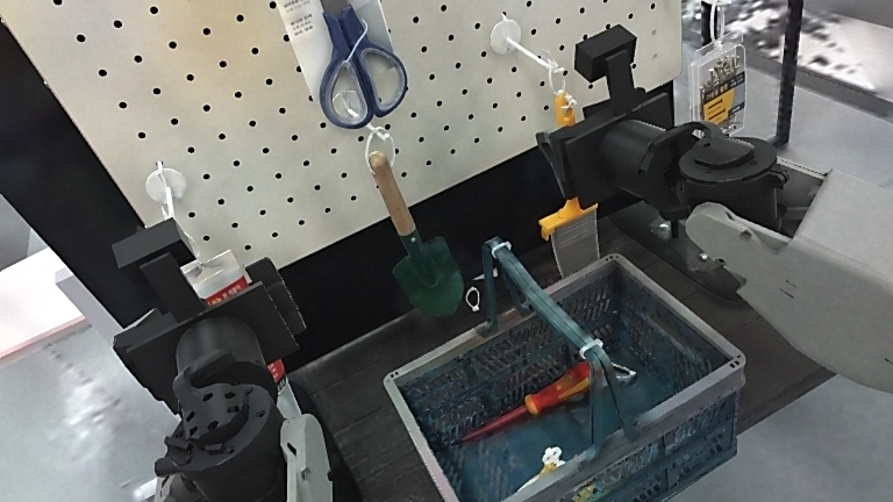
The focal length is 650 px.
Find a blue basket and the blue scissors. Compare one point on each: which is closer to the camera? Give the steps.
Blue basket: pixel (644, 429), depth ≈ 57.4 cm
Blue scissors: pixel (349, 40), depth ≈ 49.2 cm
Comparison: 49.2 < 57.4
Answer: blue scissors
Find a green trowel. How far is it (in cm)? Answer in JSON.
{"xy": [444, 288], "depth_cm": 69.1}
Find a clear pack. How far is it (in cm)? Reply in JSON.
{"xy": [708, 84], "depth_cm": 66.6}
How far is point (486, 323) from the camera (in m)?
0.705
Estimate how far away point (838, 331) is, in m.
0.416
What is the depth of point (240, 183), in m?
0.610
